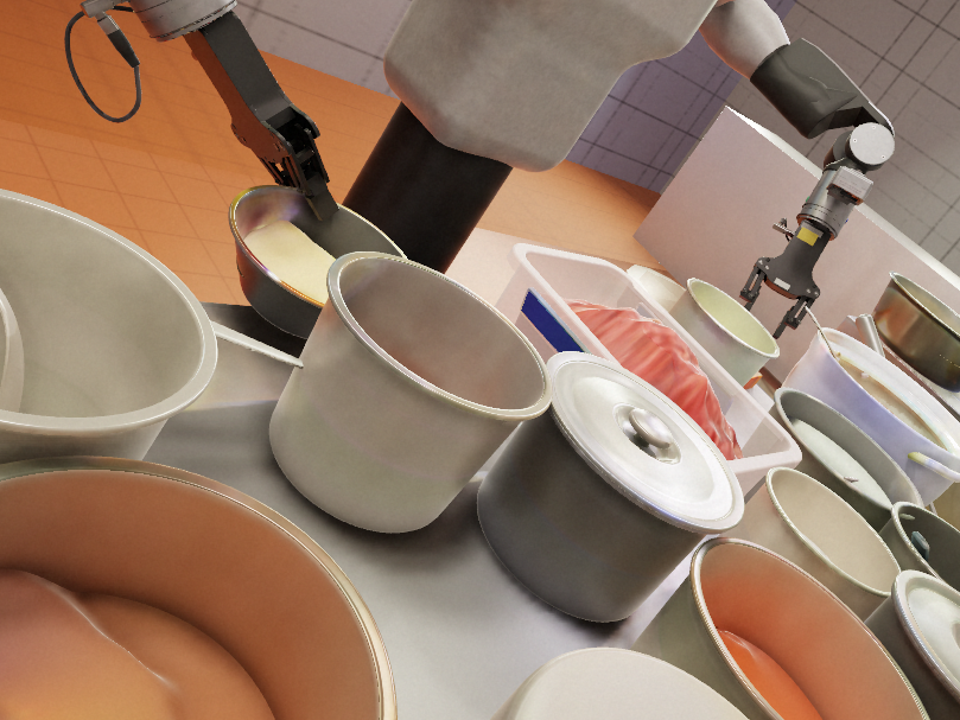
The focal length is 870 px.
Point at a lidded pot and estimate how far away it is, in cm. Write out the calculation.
Location: (563, 496)
Edge pixels: (493, 465), (660, 584)
Apparent size = √((660 − 493)² + (584 − 465)²) = 205 px
Real size ≈ 12.0 cm
Depth = focal length × real size ÷ apparent size = 870 × 12.0 ÷ 205 = 50.9 cm
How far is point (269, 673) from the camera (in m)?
0.314
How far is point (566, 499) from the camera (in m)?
0.477
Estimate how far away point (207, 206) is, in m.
2.294
